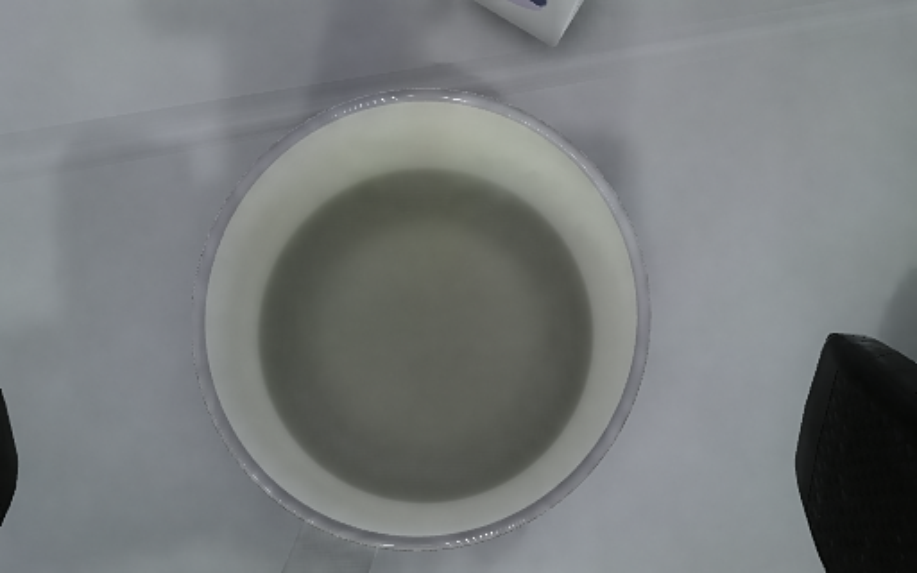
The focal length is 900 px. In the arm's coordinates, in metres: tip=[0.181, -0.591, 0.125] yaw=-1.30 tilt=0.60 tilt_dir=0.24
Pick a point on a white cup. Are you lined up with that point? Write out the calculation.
White cup: pixel (495, 375)
Going straight down, the gripper lands at: (421, 387)
Error right in the image: about 0.020 m
Error up in the image: about 0.004 m
Image right, in the arm's axes = (cos(yaw), sin(yaw)) = (cos(-1.30), sin(-1.30)) = (0.267, -0.964)
Image up, in the arm's axes = (-sin(yaw), cos(yaw)) = (0.964, 0.267)
Move = error right * image right + error up * image up = 0.020 * (0.267, -0.964) + 0.004 * (0.964, 0.267) = (0.009, -0.018) m
Goal = tip + move = (0.181, -0.591) + (0.009, -0.018) = (0.190, -0.609) m
Distance to move = sqrt(0.009^2 + (-0.018)^2) = 0.02012 m
Lined up (within 0.02 m)? 0.02012 >= 0.02, so no
